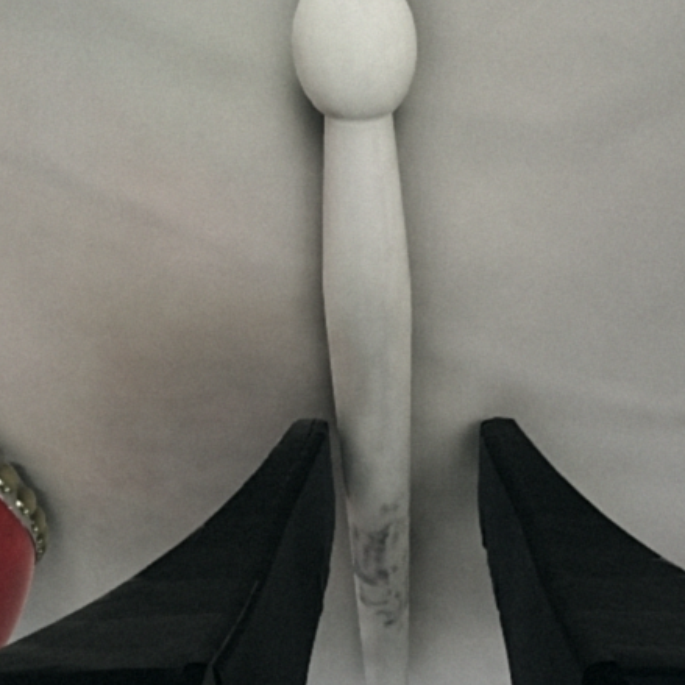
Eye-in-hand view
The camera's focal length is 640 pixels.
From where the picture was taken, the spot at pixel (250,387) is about 14.2 centimeters away.
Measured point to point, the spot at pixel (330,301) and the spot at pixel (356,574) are 8.8 centimeters apart.
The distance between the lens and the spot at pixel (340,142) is 7.7 centimeters.
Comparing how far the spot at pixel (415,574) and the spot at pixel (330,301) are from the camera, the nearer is the spot at pixel (330,301).
